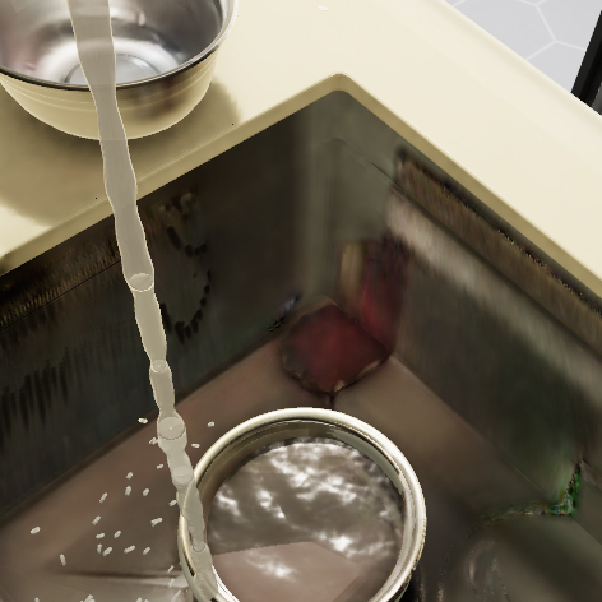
The distance of the surface at (222, 554) from the metal bowl at (410, 552) is about 12 centimetres.
Looking at the metal bowl at (410, 552) and the surface at (450, 519), the one further back is the surface at (450, 519).
Measured from the camera, the surface at (453, 513) is 57 centimetres away.
From where the picture was taken, the surface at (200, 293) is about 57 centimetres away.
Seen from the camera, of the surface at (222, 554) and the surface at (299, 260) the further one is the surface at (299, 260).
The estimated depth of the surface at (366, 232) from the camera is 59 centimetres.
